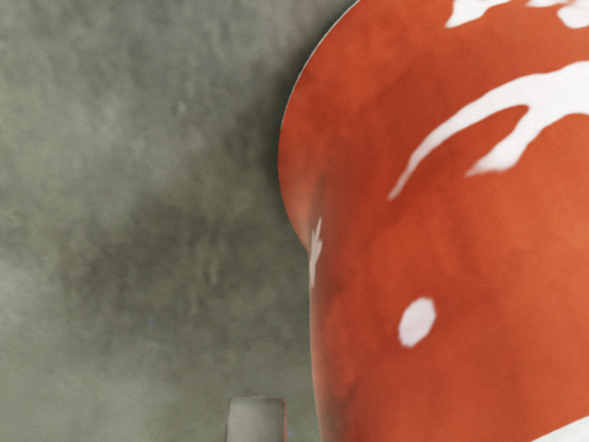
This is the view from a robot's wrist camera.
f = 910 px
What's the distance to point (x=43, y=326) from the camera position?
roughly 0.197 meters
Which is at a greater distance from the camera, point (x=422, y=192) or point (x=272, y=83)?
point (x=272, y=83)
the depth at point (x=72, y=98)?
roughly 0.161 meters
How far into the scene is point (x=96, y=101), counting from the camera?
roughly 0.162 meters
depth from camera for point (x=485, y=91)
roughly 0.119 meters
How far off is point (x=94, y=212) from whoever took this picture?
roughly 0.178 meters
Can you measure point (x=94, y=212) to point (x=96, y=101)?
roughly 0.026 meters
